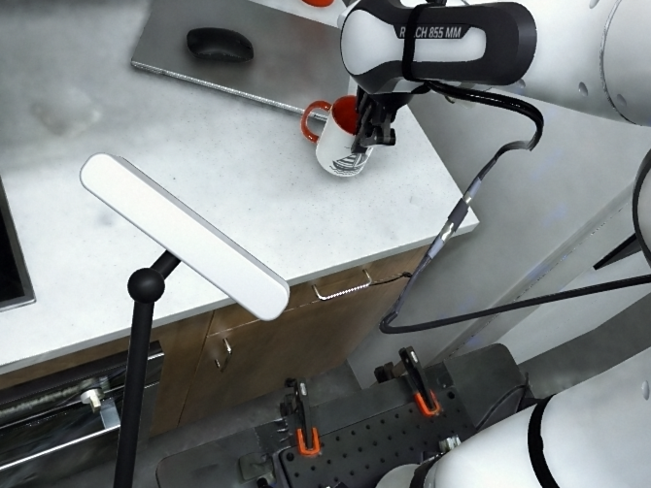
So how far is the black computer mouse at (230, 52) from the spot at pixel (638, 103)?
762 millimeters.
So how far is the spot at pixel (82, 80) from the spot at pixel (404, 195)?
545 millimeters.
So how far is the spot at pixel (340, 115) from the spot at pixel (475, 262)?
421 millimeters.
